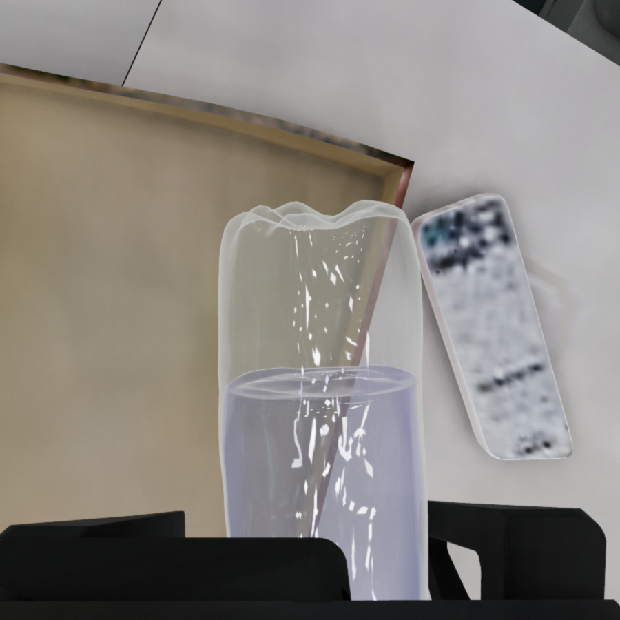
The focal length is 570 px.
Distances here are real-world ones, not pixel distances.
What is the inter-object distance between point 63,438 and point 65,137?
0.155 m

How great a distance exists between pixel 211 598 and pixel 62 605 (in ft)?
0.075

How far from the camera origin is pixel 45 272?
0.950 ft

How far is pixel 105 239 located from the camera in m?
0.289

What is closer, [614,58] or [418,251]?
[418,251]

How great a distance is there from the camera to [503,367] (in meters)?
0.292

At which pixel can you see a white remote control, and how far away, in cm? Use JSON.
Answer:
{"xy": [502, 303], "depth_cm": 28.6}

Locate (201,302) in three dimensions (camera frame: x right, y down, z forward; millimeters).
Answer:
(-56, -4, 297)

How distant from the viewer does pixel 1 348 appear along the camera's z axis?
29.5 centimetres

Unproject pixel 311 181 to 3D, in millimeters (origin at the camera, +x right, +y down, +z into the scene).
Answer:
(1, -65, 290)

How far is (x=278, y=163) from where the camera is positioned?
0.288 m

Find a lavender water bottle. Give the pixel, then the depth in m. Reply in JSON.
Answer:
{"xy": [331, 341], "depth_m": 0.141}

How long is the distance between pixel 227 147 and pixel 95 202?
71mm

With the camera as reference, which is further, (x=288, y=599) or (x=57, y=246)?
(x=57, y=246)

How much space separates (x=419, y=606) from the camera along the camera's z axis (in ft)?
0.292

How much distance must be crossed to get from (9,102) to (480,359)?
0.858ft

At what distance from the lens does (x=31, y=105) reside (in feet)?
0.903

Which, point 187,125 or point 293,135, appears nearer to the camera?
point 293,135

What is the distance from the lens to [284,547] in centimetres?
10.9
